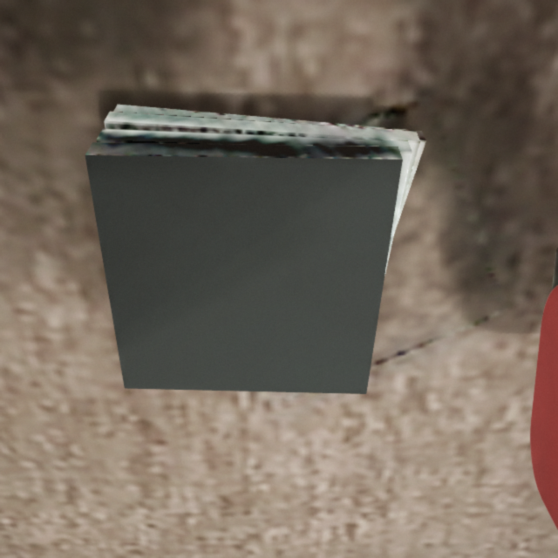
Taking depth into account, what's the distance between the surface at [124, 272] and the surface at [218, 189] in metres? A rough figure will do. 0.02 meters
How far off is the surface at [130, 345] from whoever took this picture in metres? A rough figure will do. 0.11 meters
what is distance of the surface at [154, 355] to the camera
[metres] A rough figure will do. 0.11 meters
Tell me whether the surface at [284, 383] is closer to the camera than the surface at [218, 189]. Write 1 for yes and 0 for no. 0
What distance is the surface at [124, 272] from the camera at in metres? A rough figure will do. 0.10 meters
